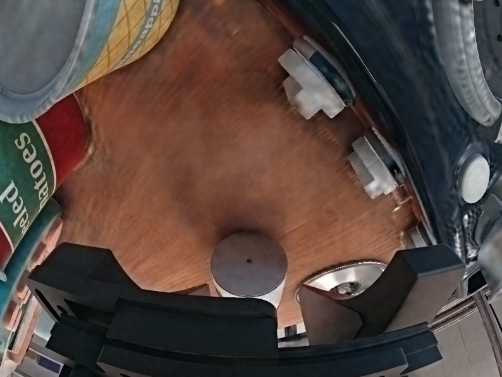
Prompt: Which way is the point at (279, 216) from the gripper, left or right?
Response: Right.

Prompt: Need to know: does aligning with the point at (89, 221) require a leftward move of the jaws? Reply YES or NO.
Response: YES.

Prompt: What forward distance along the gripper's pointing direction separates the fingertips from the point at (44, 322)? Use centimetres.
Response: 1.2 cm.

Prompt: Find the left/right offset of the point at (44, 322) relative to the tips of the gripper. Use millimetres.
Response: Left by 371 mm.

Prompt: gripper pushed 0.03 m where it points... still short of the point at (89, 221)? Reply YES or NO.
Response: NO.

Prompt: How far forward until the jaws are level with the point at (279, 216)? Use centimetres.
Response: 1.3 cm.

